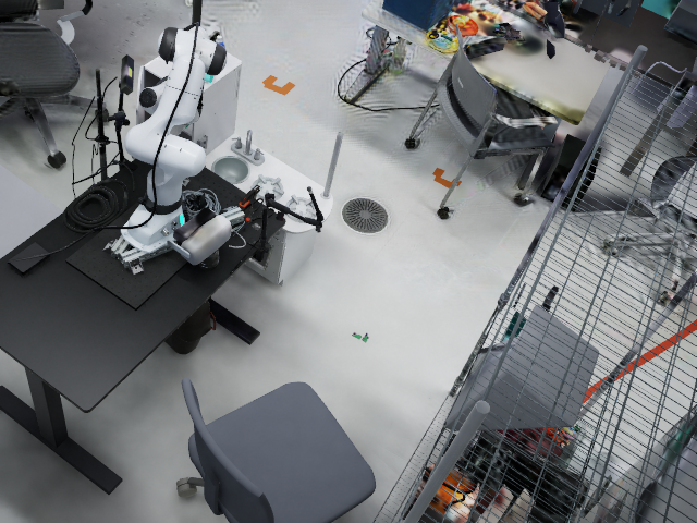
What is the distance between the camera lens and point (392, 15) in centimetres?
411.7

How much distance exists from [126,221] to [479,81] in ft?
5.568

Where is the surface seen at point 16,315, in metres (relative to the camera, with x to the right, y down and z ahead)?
(-1.031, 0.168, 2.531)

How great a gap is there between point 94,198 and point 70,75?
3.156 ft

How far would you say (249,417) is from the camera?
2698mm

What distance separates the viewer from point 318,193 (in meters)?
3.431

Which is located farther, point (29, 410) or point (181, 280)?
point (29, 410)

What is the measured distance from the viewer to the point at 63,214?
2786mm

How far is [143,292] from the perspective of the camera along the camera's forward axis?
8.701ft

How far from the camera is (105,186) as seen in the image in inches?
113.66

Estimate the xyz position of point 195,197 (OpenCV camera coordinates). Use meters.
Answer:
(-0.545, -0.227, 2.899)

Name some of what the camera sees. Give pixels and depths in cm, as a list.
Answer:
- office chair (321,483): 259.9 cm

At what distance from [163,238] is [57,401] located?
0.669 m

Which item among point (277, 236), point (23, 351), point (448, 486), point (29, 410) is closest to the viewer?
point (23, 351)

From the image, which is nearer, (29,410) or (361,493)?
(361,493)

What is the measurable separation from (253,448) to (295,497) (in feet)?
0.693

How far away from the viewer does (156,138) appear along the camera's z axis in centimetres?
248.0

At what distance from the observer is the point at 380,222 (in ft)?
13.098
